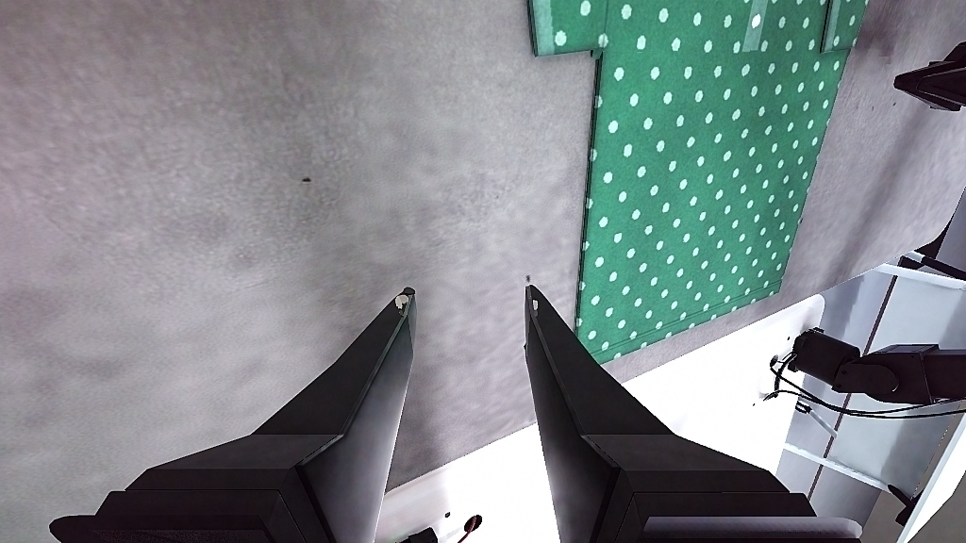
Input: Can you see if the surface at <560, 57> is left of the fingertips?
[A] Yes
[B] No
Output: [B] No
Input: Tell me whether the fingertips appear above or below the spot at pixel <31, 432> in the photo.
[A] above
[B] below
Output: [A] above
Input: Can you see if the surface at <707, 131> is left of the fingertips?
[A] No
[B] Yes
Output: [A] No
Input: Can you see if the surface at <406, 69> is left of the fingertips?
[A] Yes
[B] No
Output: [A] Yes
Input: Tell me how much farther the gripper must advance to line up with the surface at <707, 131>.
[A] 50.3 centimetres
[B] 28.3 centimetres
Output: [B] 28.3 centimetres
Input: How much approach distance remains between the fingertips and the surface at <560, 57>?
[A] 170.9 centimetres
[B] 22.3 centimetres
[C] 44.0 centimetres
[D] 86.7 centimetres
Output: [B] 22.3 centimetres
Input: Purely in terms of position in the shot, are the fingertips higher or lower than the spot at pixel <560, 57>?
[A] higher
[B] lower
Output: [B] lower
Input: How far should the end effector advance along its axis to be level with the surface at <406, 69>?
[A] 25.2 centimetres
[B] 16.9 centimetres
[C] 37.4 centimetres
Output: [B] 16.9 centimetres
